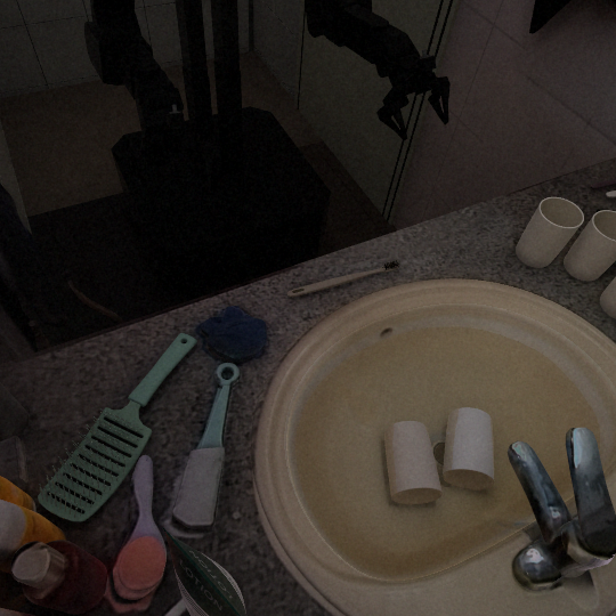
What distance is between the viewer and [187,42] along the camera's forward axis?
4.293 ft

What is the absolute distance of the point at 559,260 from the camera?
818 mm

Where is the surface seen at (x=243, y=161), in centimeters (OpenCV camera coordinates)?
(-22.3, -50.5, 174.7)

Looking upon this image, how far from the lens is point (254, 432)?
595 mm

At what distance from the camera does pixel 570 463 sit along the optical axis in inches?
19.62

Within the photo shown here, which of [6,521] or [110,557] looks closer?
[6,521]

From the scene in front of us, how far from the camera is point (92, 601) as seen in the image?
1.541ft

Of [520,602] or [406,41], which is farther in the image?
[406,41]

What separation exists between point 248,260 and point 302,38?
42.55 inches

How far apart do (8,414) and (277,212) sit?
46.21 inches

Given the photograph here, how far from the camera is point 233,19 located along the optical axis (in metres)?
1.316

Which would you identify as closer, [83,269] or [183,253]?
[183,253]

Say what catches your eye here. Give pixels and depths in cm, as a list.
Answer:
- white cup [468,452]: 64.7 cm
- lotion tube [224,606]: 34.0 cm
- brush [204,487]: 54.2 cm

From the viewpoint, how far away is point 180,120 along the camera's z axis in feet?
2.728

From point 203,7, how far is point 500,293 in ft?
7.421

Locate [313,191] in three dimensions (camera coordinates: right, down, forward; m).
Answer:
(0.016, -0.389, 1.687)

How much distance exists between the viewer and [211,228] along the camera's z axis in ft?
5.085

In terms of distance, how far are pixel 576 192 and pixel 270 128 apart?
1218 millimetres
